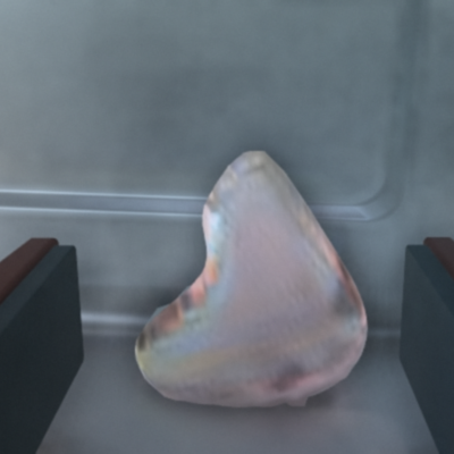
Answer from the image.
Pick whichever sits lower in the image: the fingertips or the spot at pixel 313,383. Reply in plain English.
In the image, the spot at pixel 313,383 appears lower than the fingertips.
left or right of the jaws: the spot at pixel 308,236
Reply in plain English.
Right!
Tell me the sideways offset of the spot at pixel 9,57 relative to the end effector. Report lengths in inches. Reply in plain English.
It comes to 1.5 in left.
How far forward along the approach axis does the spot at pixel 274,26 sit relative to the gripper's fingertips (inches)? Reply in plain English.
The spot at pixel 274,26: 0.6 in.
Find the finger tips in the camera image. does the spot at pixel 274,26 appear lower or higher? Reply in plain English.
The spot at pixel 274,26 is higher in the camera image.
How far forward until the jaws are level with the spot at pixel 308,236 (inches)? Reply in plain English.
Estimated 0.3 in.
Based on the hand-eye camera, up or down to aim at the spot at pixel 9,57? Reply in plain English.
Shift up, then it points at the spot at pixel 9,57.
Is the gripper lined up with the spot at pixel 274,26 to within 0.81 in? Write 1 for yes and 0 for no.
0
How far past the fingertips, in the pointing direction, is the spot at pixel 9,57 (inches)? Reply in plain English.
0.6 in.
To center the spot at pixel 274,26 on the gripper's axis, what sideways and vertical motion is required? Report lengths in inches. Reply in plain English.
The alignment correction needed for the spot at pixel 274,26 in the tool frame is 0.2 in right and 1.6 in up.
